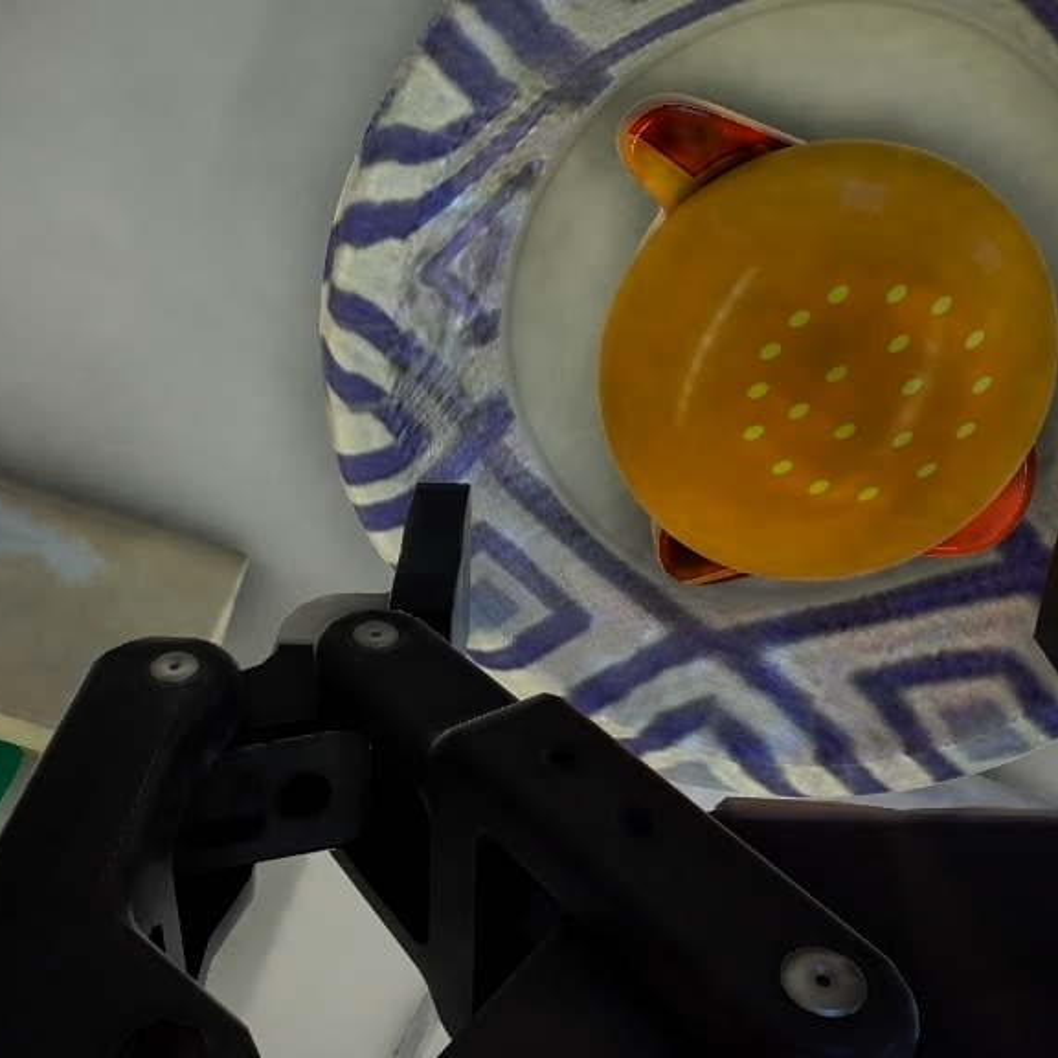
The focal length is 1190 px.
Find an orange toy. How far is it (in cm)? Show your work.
Position in the image: (768, 438)
Opposite edges: (828, 139), (828, 579)
Size in pixels = 579 - 139 = 440 px
True size ≈ 6.8 cm
Distance from the camera = focal length * true size / size in pixels = 1190 * 6.8 / 440 = 18.4 cm
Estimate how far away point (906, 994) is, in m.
0.073
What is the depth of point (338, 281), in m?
0.165
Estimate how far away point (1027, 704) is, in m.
0.194
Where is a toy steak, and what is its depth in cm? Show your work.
Position in the image: (697, 153)
Opposite edges: (649, 95), (708, 183)
Size in pixels = sqrt((708 - 649)^2 + (183 - 95)^2) = 106 px
True size ≈ 1.6 cm
Distance from the camera = focal length * true size / size in pixels = 1190 * 1.6 / 106 = 18.0 cm
